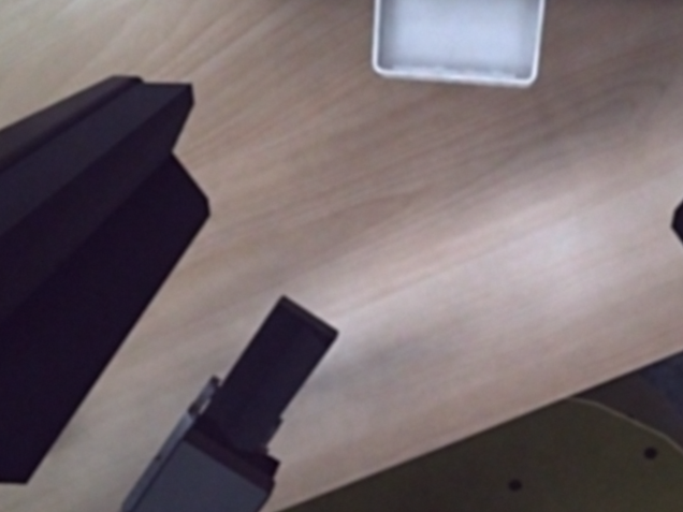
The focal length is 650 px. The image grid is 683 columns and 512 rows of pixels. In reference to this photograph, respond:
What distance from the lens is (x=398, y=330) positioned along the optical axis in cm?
31.4

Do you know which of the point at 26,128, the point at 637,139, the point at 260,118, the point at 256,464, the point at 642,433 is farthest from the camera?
the point at 642,433

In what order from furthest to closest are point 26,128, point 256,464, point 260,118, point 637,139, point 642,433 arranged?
point 642,433, point 260,118, point 637,139, point 256,464, point 26,128

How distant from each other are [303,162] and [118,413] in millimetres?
165

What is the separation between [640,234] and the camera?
0.281 m

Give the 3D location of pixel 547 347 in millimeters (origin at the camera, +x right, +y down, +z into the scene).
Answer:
(98, 43, 303)

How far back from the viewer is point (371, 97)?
28.7cm

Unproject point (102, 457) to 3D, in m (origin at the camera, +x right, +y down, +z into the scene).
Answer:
(-0.124, 0.105, 0.363)

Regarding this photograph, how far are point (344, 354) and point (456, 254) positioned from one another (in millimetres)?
75

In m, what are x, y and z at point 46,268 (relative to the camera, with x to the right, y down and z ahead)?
(-0.029, 0.001, 0.069)

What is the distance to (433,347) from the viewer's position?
1.028ft

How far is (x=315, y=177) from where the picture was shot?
30.1 centimetres

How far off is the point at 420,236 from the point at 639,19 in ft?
0.435

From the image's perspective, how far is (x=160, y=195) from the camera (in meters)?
0.095

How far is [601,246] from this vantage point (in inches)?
11.24

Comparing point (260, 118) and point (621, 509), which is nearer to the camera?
point (260, 118)

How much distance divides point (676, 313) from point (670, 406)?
0.497 m

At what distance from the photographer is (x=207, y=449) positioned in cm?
14.6

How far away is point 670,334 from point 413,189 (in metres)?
0.137

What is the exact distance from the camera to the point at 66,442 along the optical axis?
364mm

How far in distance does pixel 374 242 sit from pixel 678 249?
13.8 centimetres

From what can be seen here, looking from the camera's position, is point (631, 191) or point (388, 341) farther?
point (388, 341)

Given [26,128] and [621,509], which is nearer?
[26,128]
